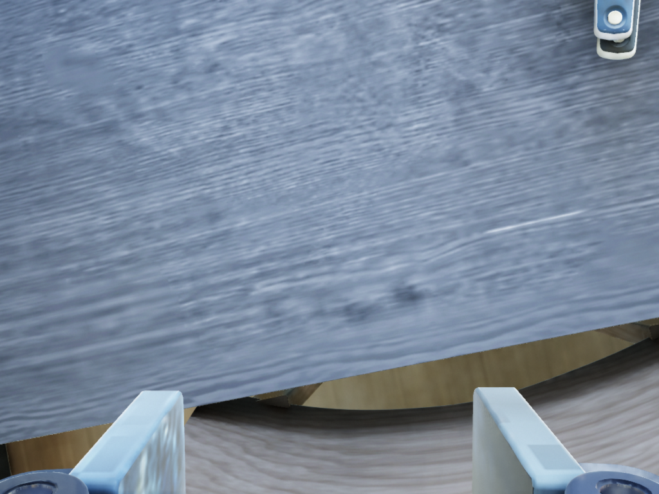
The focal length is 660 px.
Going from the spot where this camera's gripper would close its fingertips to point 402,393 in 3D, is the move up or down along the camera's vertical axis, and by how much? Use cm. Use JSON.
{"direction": "down", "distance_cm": 24.3}

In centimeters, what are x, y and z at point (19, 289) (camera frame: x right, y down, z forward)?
(-25.4, 3.5, 54.0)

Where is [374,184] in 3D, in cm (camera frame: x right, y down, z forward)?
(3.4, -4.7, 49.9)

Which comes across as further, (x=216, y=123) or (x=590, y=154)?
(x=216, y=123)

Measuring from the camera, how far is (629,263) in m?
0.473

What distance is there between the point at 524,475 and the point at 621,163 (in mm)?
441

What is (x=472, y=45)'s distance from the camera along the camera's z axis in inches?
19.22

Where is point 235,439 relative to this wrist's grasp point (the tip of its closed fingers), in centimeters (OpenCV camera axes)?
(-7.1, 11.2, 38.3)

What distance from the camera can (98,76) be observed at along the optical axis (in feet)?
1.738

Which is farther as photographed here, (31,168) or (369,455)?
(31,168)

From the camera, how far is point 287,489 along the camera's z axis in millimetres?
451

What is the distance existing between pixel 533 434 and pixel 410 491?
0.378m

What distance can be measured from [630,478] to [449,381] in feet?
3.947

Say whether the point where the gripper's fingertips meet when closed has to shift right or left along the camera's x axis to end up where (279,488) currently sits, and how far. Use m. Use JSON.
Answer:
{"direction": "left", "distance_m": 0.034}

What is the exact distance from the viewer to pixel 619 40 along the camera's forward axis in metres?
0.428

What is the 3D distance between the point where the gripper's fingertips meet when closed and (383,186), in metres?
0.389

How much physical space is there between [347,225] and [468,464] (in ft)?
0.632

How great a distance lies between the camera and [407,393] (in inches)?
49.25

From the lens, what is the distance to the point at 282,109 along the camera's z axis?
0.509 meters

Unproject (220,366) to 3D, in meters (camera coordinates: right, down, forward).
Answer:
(-0.085, 0.093, 0.516)

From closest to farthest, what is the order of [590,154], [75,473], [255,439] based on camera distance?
[75,473] → [590,154] → [255,439]

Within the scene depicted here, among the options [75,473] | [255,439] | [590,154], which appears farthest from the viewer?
[255,439]

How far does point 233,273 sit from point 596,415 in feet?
0.935

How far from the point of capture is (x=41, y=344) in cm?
53.7

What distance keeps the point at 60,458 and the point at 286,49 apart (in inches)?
45.27

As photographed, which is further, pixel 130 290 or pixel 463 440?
pixel 130 290

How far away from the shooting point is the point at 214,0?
51.6cm
